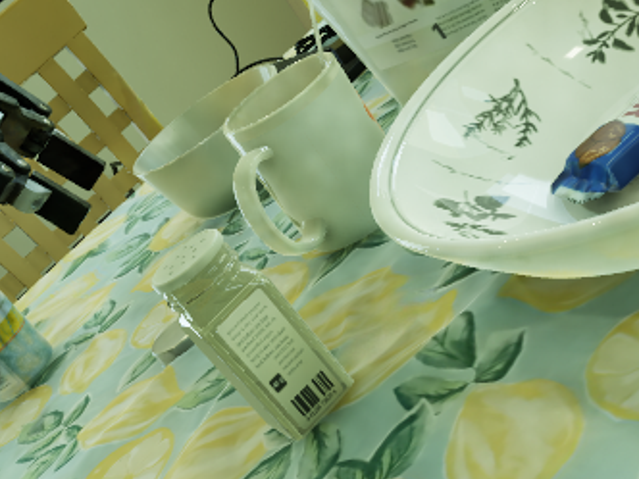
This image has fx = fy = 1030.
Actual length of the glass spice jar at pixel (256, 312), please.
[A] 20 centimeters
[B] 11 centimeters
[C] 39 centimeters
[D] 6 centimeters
[B] 11 centimeters

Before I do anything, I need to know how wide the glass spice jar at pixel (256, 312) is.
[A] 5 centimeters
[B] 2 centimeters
[A] 5 centimeters

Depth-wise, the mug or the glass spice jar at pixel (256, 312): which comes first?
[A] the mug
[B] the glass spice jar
[B] the glass spice jar

